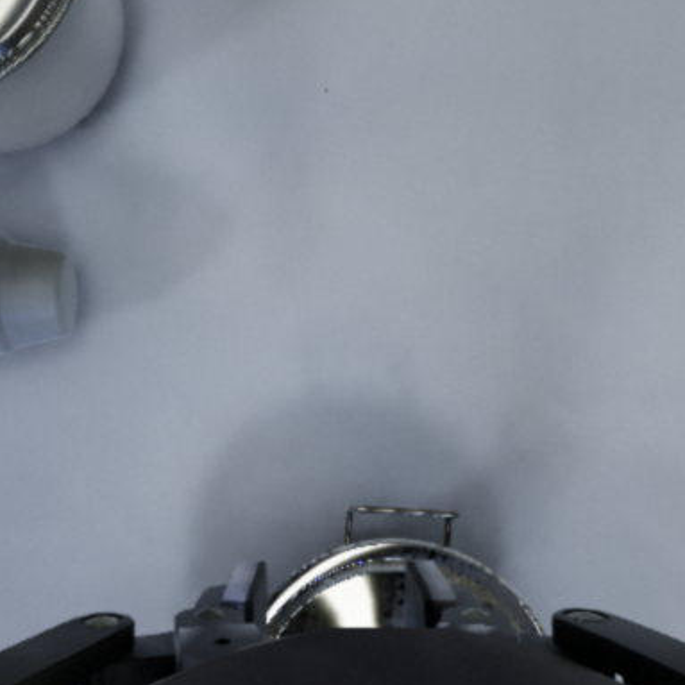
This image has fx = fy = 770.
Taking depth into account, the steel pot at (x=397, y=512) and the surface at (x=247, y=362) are 3.1 inches apart.
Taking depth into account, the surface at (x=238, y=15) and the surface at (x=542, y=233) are 5.3 inches apart.
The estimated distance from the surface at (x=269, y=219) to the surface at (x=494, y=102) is 3.6 inches.
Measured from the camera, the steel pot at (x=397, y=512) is 8.8 inches away.
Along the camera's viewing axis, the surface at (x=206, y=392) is 10.5 inches out.
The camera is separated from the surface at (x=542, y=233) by 10.8 inches.
